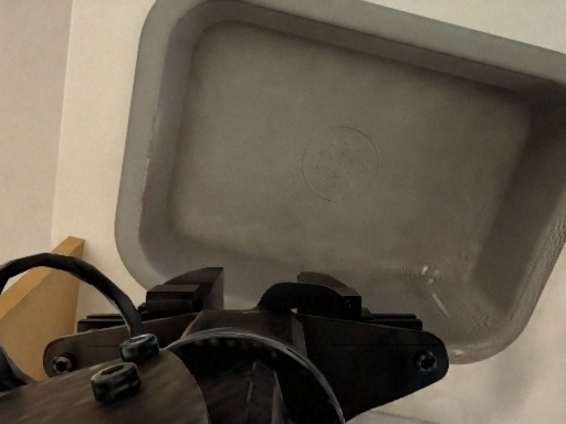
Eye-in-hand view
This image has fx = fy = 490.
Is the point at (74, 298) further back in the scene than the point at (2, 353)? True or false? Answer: true
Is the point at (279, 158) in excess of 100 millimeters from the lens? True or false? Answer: true
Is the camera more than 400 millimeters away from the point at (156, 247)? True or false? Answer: false
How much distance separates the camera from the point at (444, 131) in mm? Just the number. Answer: 314
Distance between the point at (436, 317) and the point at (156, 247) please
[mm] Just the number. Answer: 181
